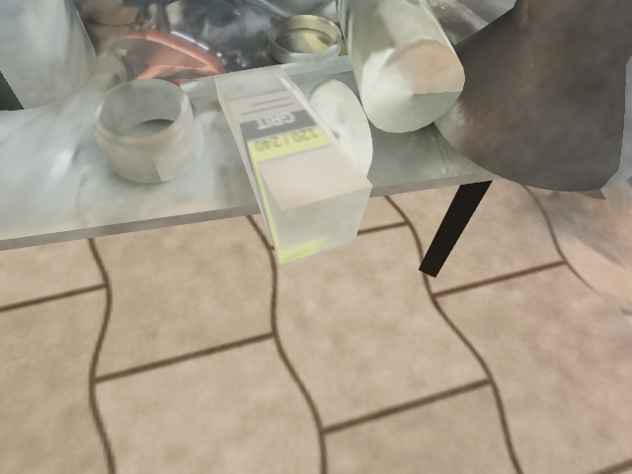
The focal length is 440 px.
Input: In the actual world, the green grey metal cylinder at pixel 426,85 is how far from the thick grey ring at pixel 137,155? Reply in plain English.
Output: The distance is about 20.4 cm.
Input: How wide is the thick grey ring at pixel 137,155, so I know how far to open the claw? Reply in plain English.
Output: Somewhere near 7.1 cm.
